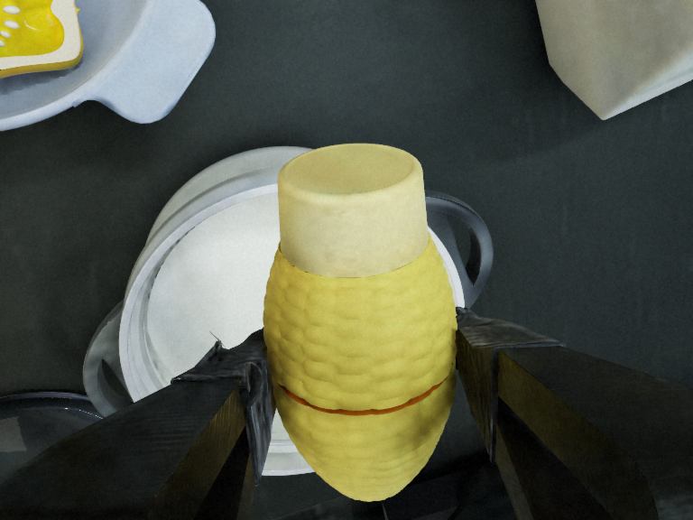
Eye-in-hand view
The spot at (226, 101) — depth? 10.0 inches
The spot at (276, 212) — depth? 10.8 inches
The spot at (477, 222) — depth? 9.5 inches
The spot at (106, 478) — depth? 3.1 inches
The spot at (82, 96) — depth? 7.5 inches
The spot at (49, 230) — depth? 10.3 inches
